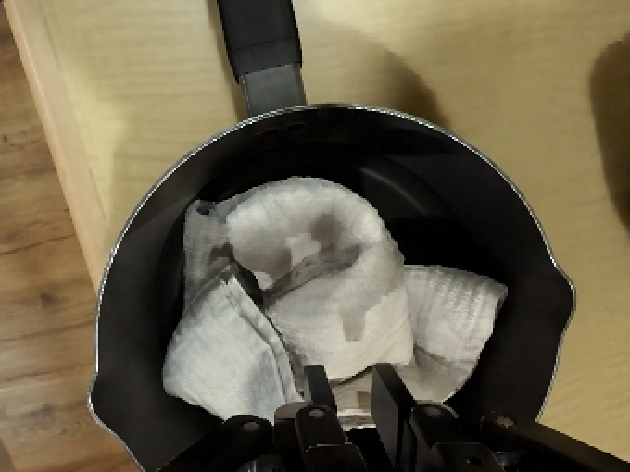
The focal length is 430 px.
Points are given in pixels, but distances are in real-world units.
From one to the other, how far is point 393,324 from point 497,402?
7.4 cm

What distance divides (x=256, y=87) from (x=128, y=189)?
0.111 metres

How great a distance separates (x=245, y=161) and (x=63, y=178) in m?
0.106

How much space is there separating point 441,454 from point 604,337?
0.863ft

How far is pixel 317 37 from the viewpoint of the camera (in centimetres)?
25.7

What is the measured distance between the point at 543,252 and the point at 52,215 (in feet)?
3.481

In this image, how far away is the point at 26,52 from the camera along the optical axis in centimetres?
24.4

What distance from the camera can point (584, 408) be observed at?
0.964 feet

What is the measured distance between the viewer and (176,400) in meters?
0.236

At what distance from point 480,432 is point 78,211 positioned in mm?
240

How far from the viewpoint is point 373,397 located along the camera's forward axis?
0.156 meters

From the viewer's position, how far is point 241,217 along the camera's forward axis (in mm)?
171

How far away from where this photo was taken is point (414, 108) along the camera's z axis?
10.42 inches

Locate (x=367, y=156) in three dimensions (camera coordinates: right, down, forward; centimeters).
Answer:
(3.0, -4.2, 25.5)

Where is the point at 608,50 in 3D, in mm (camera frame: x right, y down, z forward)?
(169, -102, 273)

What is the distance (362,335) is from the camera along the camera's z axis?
0.191 meters

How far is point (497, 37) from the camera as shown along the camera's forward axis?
0.872 ft

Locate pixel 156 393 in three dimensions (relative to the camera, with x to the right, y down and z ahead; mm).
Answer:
(-86, 87, 220)
